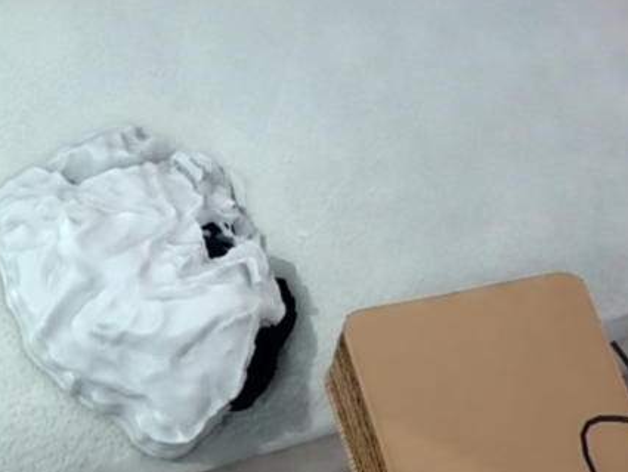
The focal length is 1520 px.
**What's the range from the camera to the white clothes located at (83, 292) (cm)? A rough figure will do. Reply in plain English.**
The depth is 169 centimeters.

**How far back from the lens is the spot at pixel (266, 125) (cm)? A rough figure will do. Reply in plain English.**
Maybe 194 centimeters.

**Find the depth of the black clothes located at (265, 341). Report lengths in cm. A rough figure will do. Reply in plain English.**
It's roughly 177 centimeters from the lens.

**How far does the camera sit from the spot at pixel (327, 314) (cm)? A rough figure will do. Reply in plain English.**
182 centimeters, roughly.

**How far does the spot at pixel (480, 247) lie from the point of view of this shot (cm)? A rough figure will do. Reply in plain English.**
Around 188 centimeters.

